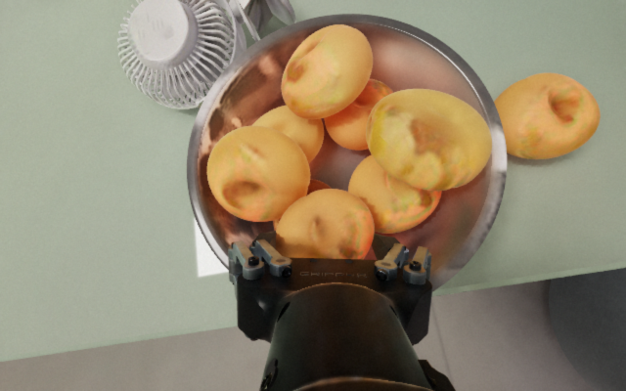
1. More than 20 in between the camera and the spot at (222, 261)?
No
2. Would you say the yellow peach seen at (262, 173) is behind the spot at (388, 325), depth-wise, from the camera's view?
Yes
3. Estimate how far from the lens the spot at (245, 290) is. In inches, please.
Around 4.1 in
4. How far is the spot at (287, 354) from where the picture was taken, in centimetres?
Around 6.1 cm
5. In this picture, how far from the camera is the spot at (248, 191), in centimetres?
Around 19.7 cm
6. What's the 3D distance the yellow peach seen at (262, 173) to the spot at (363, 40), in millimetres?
Around 135 mm
